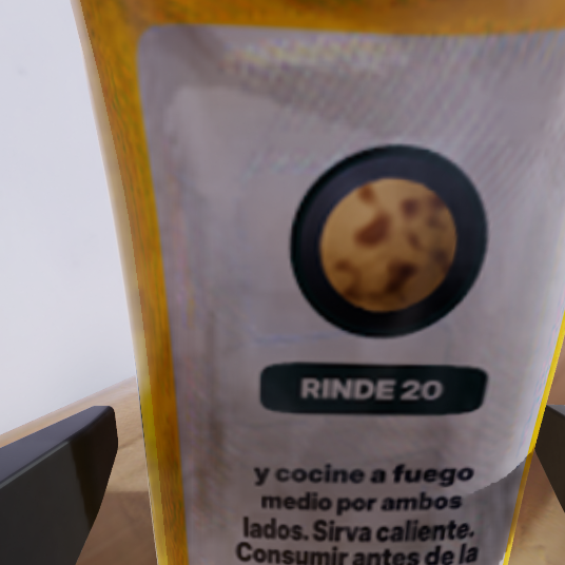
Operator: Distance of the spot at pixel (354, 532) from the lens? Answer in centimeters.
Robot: Somewhere near 9.1 cm.
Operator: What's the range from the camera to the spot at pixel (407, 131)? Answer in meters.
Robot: Maybe 0.069 m.
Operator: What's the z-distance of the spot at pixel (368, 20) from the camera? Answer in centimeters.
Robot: The camera is 6.5 cm from the spot at pixel (368, 20).
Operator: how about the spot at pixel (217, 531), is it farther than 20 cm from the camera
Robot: Nope.
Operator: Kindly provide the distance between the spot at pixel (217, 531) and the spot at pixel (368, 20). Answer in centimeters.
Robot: Looks like 8.4 cm.
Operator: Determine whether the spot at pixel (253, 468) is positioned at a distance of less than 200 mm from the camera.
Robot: Yep.
